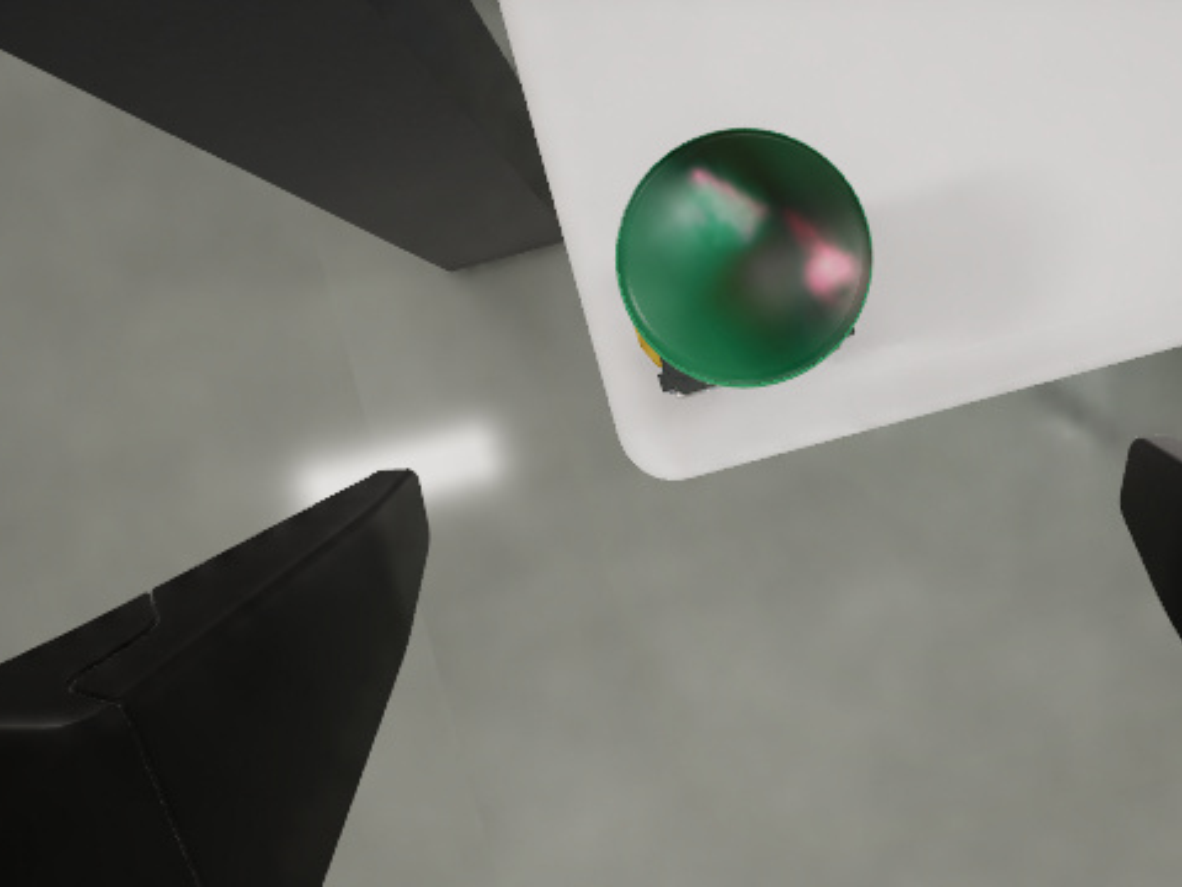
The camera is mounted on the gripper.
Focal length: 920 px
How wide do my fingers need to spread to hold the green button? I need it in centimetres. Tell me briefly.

My estimate is 3.8 cm.

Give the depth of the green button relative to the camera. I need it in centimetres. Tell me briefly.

It's about 13.6 cm away.

